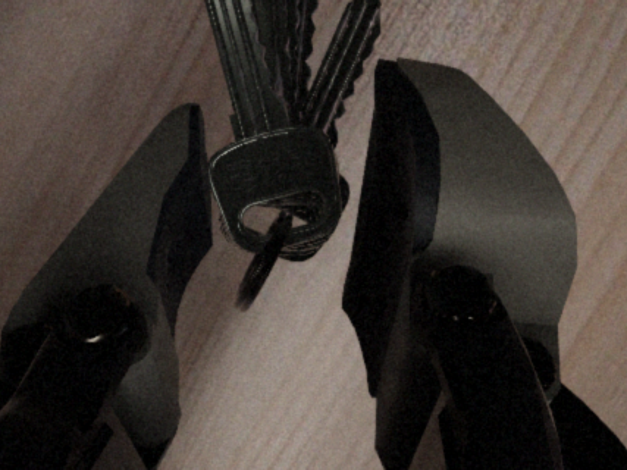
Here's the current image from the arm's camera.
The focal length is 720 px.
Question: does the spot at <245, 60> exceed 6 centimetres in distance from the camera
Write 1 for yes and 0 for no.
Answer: 1

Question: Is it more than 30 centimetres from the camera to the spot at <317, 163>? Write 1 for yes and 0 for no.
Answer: 0

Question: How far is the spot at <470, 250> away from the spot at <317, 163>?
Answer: ~4.9 centimetres

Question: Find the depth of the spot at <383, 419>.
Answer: ~10.2 centimetres

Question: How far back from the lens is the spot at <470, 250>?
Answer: ~8.5 centimetres

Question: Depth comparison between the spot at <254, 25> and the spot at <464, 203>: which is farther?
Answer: the spot at <254, 25>

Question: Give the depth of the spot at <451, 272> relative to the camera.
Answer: ~8.1 centimetres

